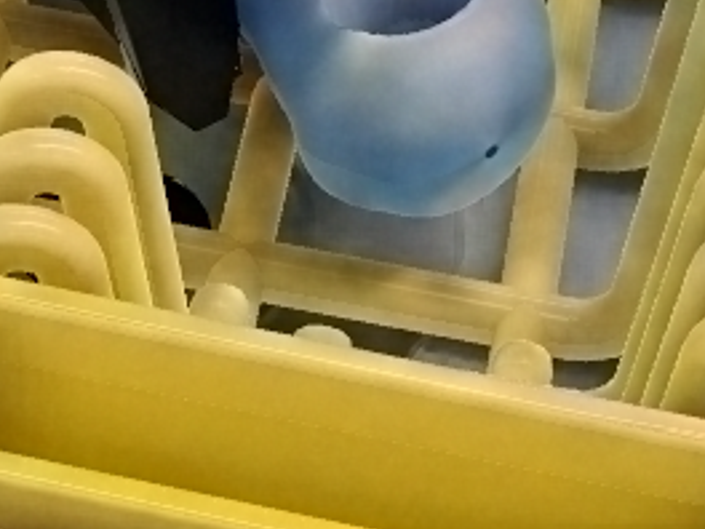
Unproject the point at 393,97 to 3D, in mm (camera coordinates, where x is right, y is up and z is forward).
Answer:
(3, 14, 317)

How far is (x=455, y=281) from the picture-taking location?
1.100ft

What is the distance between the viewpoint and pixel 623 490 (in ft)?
0.861

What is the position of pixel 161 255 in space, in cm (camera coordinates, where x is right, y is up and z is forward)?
(-1.5, 0.1, 30.4)

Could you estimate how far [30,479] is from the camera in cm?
24.6

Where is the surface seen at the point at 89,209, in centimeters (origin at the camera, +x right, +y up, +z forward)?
(-2.0, 0.4, 28.9)

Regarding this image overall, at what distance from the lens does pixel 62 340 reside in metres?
0.259

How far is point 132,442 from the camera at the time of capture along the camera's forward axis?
26.8cm

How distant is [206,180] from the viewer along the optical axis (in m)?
0.353

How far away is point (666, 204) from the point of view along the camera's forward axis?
320mm

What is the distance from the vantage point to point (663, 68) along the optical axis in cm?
34.3

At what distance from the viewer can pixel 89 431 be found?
0.268 metres
